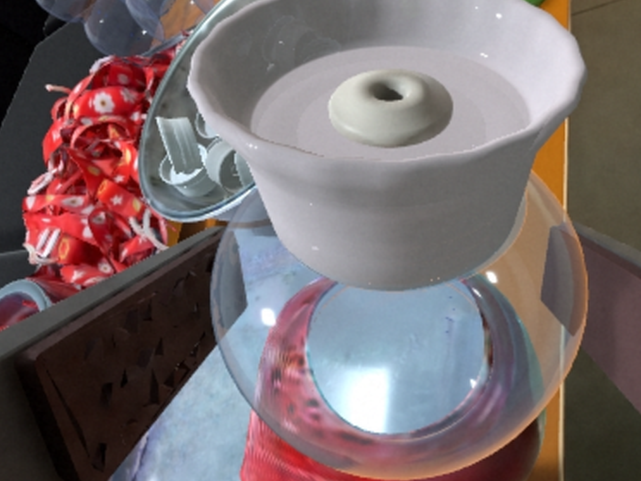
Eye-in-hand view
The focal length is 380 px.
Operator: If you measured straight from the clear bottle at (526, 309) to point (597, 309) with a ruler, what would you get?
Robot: Approx. 2.1 centimetres
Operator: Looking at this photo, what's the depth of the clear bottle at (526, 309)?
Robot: Approx. 5.0 centimetres
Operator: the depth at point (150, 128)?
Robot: Approx. 45.1 centimetres
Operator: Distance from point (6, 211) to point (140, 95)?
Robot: Approx. 58.0 centimetres
